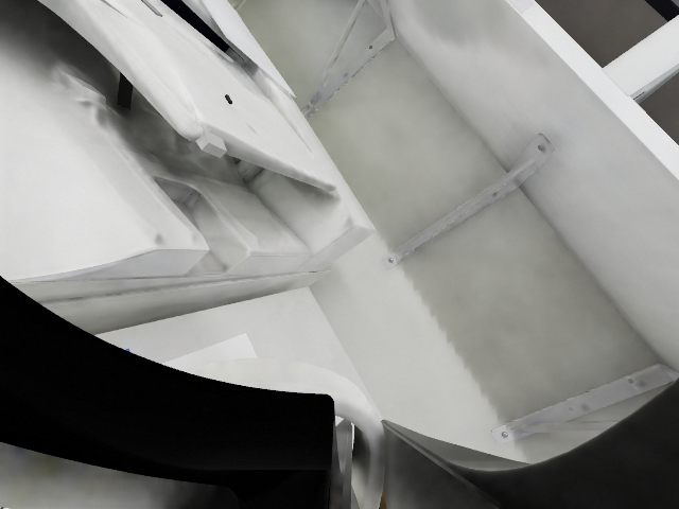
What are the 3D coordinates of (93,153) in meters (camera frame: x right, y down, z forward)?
(-0.188, -0.078, 0.218)

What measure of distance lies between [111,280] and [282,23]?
80.1 centimetres

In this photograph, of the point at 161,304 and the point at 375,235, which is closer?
the point at 161,304

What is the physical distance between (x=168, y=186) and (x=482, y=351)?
57.7 cm

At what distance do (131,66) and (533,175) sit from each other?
0.51 m

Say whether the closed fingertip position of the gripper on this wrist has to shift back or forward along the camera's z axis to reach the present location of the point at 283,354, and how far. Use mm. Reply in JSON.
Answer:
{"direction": "forward", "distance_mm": 226}

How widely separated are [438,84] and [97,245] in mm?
618

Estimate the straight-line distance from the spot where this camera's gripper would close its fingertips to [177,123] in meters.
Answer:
0.19

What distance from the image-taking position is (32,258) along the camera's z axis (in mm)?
145

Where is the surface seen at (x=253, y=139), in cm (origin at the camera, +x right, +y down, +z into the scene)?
(-7.0, -9.4, 23.1)

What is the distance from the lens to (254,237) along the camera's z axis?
0.30 m

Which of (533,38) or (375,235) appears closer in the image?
(533,38)

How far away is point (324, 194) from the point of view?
0.38m

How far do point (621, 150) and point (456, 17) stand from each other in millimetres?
252

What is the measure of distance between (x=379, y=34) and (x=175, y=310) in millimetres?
687

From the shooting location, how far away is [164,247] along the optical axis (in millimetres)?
186

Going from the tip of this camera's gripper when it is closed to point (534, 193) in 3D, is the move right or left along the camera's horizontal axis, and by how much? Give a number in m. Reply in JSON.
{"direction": "right", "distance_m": 0.323}

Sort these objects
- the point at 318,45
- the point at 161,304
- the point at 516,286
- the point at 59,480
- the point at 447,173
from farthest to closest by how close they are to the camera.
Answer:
the point at 318,45 > the point at 447,173 > the point at 516,286 > the point at 161,304 > the point at 59,480

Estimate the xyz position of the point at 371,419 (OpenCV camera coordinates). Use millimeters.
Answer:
(9, 46, 80)

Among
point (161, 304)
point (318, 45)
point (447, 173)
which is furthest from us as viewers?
point (318, 45)

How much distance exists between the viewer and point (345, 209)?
1.222 feet

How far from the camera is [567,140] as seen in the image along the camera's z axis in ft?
1.03

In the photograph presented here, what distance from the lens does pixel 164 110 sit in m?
0.17

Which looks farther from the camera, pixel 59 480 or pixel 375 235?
pixel 375 235

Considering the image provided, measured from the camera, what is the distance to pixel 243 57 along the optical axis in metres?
0.41

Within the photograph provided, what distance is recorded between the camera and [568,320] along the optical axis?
0.50 meters

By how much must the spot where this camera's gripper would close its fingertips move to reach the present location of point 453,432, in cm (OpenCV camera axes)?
(21.9, 29.1, 46.5)
